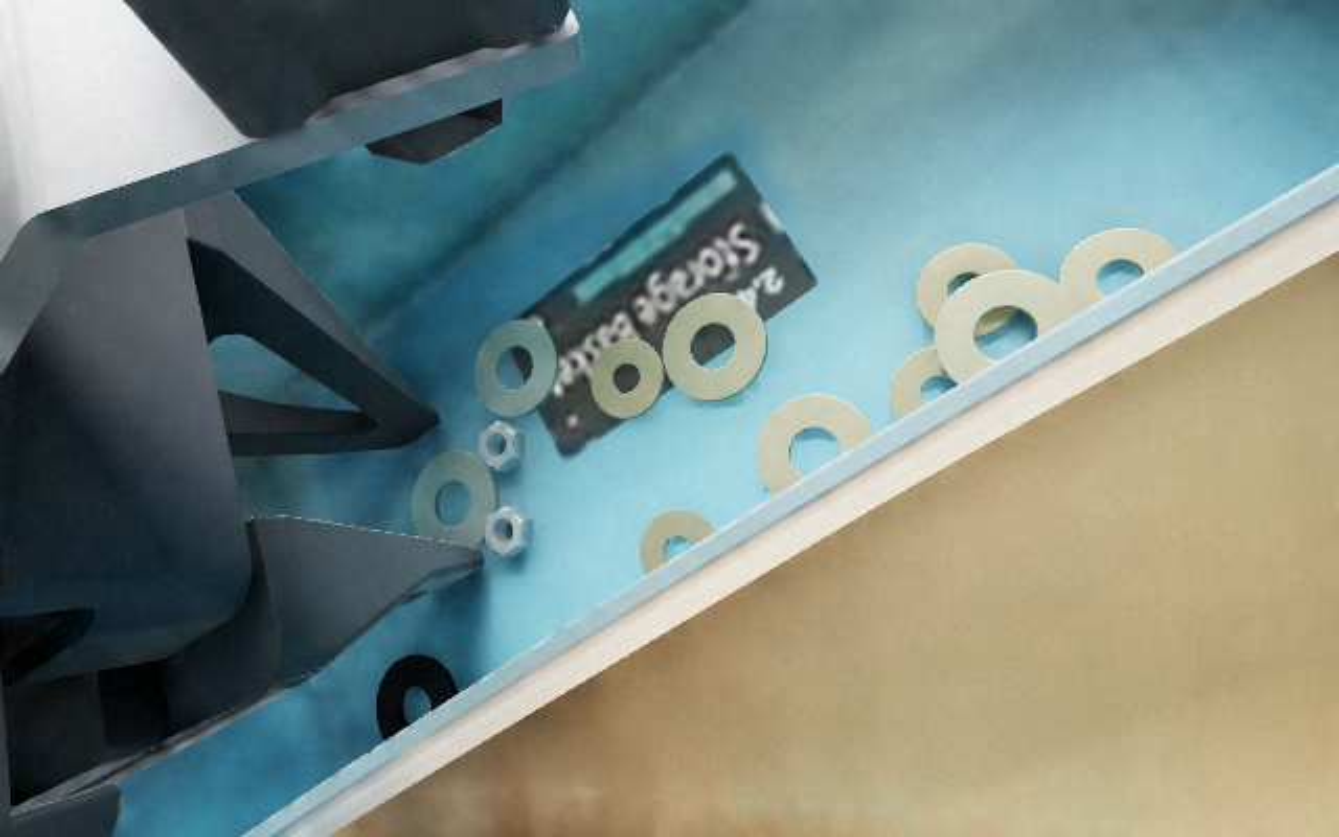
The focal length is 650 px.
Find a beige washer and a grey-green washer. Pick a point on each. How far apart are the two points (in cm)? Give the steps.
Beige washer: pixel (676, 350), depth ≈ 13.8 cm
Grey-green washer: pixel (522, 406), depth ≈ 15.2 cm
Gap in the image plane ≈ 3.8 cm
Depth gap = 15.2 − 13.8 = 1.4 cm
Straight-line distance = √(gap in the image plane² + depth gap²) = √(3.8² + 1.4²) = 4.0 cm
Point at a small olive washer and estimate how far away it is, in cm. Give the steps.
Position in the image: (603, 392)
Edges: (628, 338), (628, 417)
Span in the image = 417 − 338 = 79 px
True span ≈ 1.7 cm
Depth = focal length × true span / span in the image = 650 × 1.7 / 79 = 14.0 cm
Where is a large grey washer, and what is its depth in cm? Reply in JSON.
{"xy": [475, 471], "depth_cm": 15.5}
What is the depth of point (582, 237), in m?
0.154
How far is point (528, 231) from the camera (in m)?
0.160
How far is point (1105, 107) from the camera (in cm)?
11.3
